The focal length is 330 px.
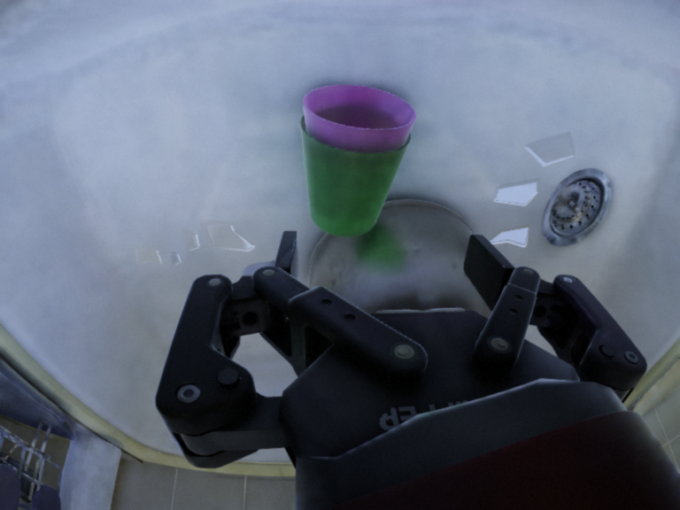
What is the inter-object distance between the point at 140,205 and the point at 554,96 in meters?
0.41

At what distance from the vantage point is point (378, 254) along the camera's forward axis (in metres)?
0.26

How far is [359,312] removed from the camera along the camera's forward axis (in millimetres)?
87

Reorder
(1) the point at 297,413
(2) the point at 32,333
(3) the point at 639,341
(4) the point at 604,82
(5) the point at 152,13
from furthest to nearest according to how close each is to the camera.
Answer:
(3) the point at 639,341
(4) the point at 604,82
(2) the point at 32,333
(5) the point at 152,13
(1) the point at 297,413

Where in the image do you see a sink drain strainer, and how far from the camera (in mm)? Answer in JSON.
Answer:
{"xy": [584, 212], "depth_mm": 345}

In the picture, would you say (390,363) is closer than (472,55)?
Yes

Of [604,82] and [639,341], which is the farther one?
[639,341]

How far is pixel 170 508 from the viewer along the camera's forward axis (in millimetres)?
317

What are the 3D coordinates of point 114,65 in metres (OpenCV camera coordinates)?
(-0.184, -0.154, 0.195)

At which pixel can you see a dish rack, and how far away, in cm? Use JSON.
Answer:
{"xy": [24, 397], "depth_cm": 21.6}

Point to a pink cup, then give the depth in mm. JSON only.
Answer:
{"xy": [367, 132], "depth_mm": 184}

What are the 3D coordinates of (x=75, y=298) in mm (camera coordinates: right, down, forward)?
(-267, 44, 259)

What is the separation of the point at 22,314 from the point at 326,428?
0.30m

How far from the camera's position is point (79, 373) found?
9.88 inches

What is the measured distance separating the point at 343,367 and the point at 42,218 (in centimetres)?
31.0

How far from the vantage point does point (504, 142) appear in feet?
0.88

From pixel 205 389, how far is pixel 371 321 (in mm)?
44

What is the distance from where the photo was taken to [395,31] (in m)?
0.20

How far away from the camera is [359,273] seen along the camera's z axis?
256mm

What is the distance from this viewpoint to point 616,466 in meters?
0.02
